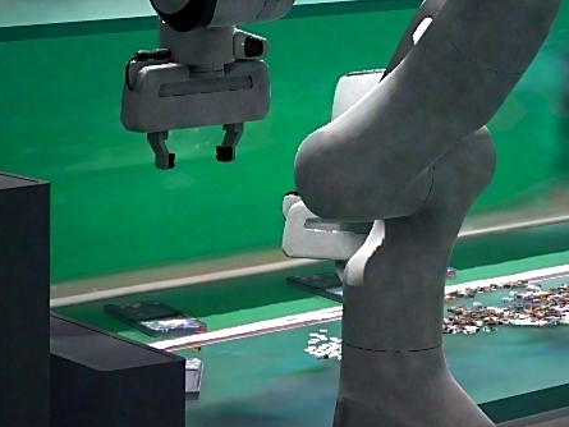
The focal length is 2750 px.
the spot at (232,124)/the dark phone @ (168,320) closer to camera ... The spot at (232,124)
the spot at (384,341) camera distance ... 2.93m
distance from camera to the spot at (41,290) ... 2.83m
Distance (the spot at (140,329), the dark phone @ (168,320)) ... 0.05m
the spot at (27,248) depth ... 2.80m
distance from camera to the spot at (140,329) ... 3.76m
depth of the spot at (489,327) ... 3.69m
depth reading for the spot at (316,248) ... 3.60m
